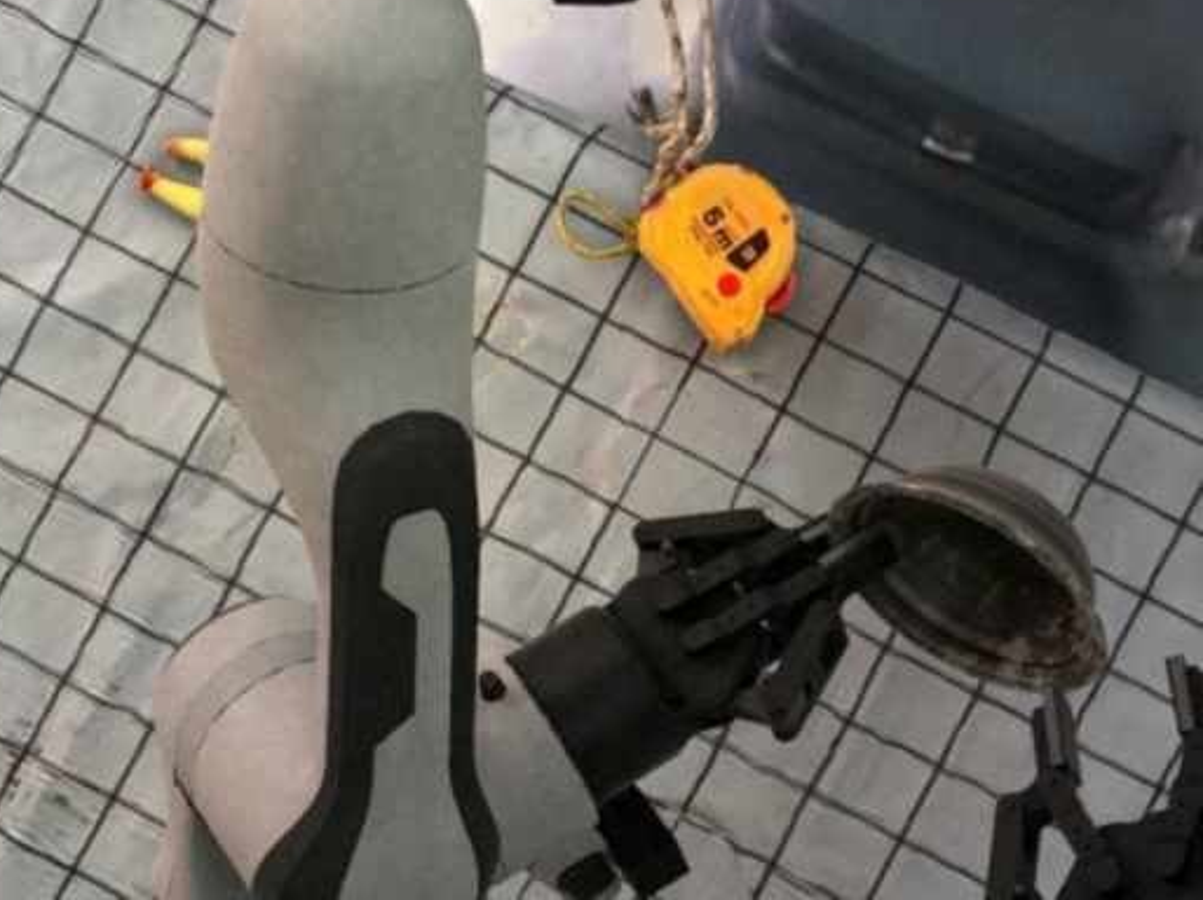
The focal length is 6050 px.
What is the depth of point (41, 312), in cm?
286.1
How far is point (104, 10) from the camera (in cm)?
288.3
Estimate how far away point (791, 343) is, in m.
2.833
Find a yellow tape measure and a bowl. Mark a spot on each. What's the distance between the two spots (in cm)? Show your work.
Yellow tape measure: pixel (711, 261), depth ~ 280.8 cm
Bowl: pixel (1016, 617), depth ~ 261.0 cm
Difference in the image plane ~ 19.9 cm
Depth difference = 280.8 - 261.0 = 19.8 cm
Total distance = sqrt(difference in the image plane**2 + depth difference**2) = sqrt(19.9**2 + 19.8**2) = 28.1 cm
